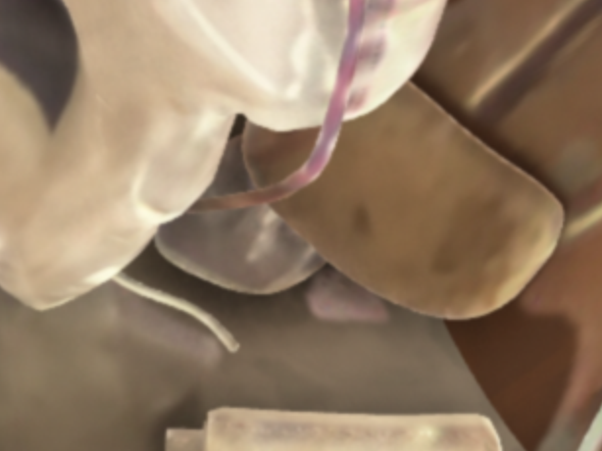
What depth does the camera see the point at 138,395 at, in centimeters? -> 46.2 cm
the depth at the point at 0,171, in centimeters? -> 41.3 cm
Camera distance of the point at 153,446, in centimeters? -> 46.0 cm
Between the point at 0,171 and the point at 553,81, how far is it, in centimeters? -> 16.4 cm
If I'm looking through this camera, how far away is the point at 553,81, in centimeters? -> 50.1 cm
how far apart the point at 193,104 and the point at 153,446
Give it in centimeters. -> 9.3 cm
How far does the camera sit from the point at 469,199, in centimeters? -> 46.5 cm
How much distance separates the camera from the point at 193,104, in centimeters? -> 41.9 cm
